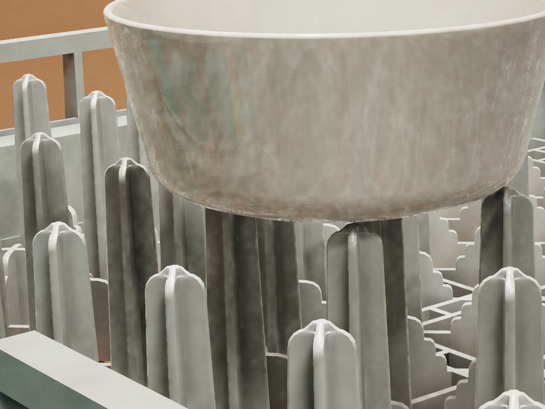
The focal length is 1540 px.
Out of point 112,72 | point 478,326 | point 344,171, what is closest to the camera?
point 478,326

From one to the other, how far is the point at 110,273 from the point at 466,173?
0.454ft

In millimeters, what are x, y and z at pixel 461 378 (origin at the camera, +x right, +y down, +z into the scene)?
(61, 56, 497)

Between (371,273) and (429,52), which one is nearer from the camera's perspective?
(429,52)

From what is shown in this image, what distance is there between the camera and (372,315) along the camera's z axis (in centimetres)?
38.1

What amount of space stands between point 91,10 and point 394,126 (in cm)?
50.8

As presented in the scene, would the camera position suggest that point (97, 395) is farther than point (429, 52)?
No

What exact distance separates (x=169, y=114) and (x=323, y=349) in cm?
9.6

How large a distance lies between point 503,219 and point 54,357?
0.548ft

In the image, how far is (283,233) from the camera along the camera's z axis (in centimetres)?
49.6

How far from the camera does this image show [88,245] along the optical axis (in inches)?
23.07

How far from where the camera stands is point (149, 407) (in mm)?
251

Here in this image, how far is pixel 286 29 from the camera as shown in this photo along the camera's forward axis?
45.8 centimetres

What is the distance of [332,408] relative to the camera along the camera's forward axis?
30.8 centimetres

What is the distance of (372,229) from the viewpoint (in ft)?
1.466

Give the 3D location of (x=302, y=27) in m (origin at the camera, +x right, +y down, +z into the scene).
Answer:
(0.009, -0.053, 0.458)

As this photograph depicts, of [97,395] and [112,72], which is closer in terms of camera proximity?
[97,395]

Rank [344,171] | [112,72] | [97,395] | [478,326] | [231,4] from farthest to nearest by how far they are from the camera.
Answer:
1. [112,72]
2. [231,4]
3. [344,171]
4. [478,326]
5. [97,395]

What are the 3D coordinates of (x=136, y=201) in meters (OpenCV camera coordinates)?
(-0.041, -0.001, 0.461)

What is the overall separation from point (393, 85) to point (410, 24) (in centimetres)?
10.5

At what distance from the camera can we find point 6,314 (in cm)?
55.7

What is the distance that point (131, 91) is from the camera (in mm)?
390

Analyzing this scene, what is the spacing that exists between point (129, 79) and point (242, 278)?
0.225 ft
